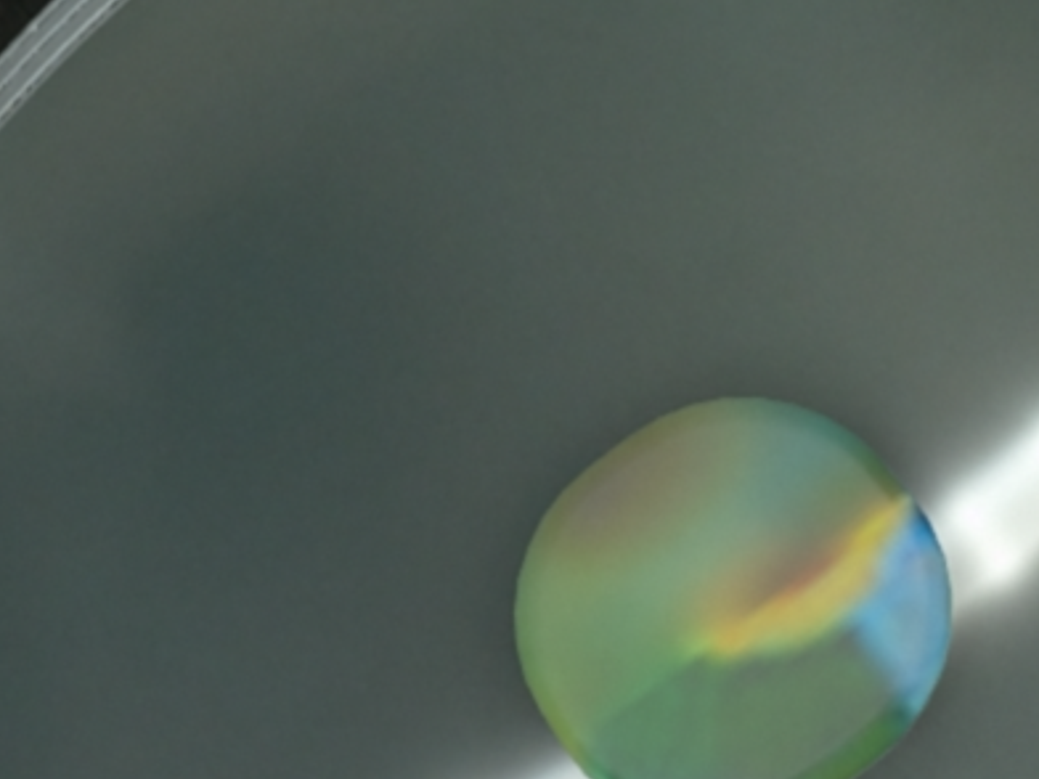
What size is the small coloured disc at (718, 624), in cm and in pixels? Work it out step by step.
Real size ≈ 4.6 cm
Opposite edges: (562, 742), (903, 486)
Apparent size = √((903 − 562)² + (742 − 486)²) = 426 px
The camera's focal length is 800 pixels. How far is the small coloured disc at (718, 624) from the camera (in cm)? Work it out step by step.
Depth = focal length × real size / apparent size = 800 × 4.6 / 426 = 8.6 cm
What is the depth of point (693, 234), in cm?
11.3
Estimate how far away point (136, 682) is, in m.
0.114
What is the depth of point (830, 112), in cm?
11.4
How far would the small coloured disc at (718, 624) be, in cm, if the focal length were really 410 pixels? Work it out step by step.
Depth = focal length × real size / apparent size = 410 × 4.6 / 426 = 4.4 cm
